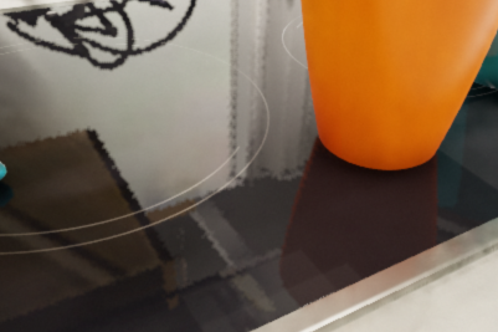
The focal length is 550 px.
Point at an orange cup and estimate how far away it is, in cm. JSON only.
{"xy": [399, 29], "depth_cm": 17.0}
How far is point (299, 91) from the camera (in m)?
0.268
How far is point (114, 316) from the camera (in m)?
0.150
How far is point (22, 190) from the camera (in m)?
0.193
